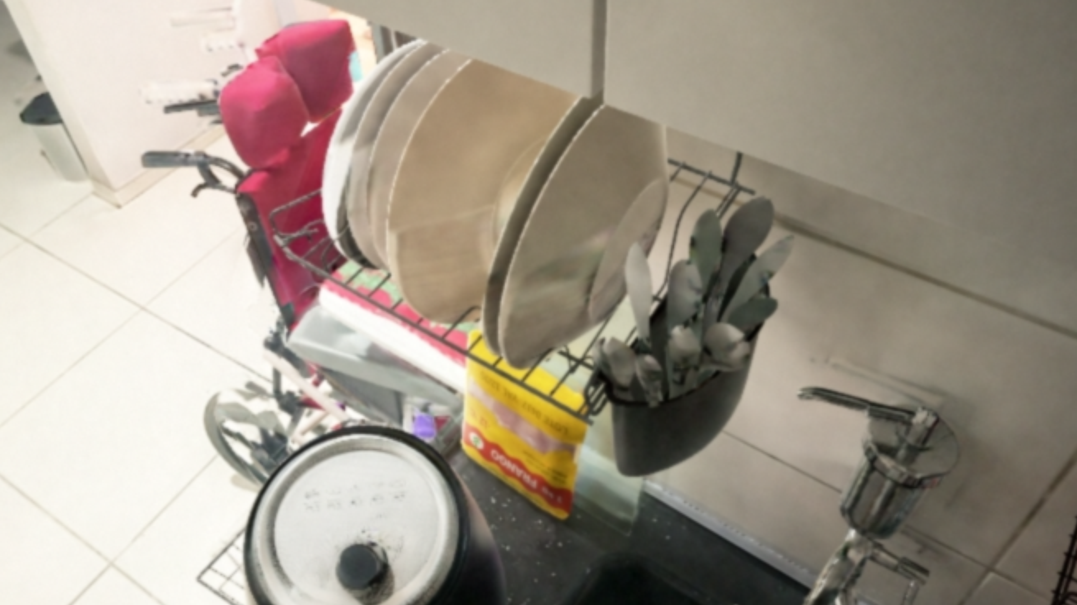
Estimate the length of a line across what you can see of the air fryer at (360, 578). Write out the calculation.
True size ≈ 25.6 cm
Edge pixels: (243, 578), (504, 578)
Apparent size = 504 − 243 = 261 px
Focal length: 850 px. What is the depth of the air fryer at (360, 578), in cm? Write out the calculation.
Distance = focal length × true size / apparent size = 850 × 25.6 / 261 = 83.4 cm
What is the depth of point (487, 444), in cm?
113.3
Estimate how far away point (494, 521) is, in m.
1.149
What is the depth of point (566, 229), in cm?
56.9
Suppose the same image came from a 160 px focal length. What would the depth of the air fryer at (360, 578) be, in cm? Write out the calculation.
Distance = focal length × true size / apparent size = 160 × 25.6 / 261 = 15.7 cm
